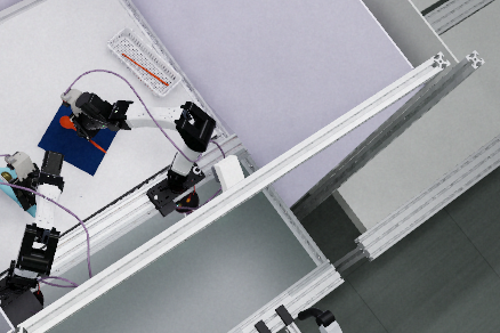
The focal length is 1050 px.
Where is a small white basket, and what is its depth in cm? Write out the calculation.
Location: (127, 31)
Edge pixels: (115, 35), (172, 89)
Span in the image = sqrt((172 - 115)^2 + (89 - 35)^2) = 79 px
Physical span ≈ 26.5 cm
Distance from the camera = focal length * physical span / span in the image = 1050 * 26.5 / 79 = 352.2 cm
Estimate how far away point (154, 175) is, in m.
3.40
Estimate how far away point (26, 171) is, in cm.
303.9
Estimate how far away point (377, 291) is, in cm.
432.6
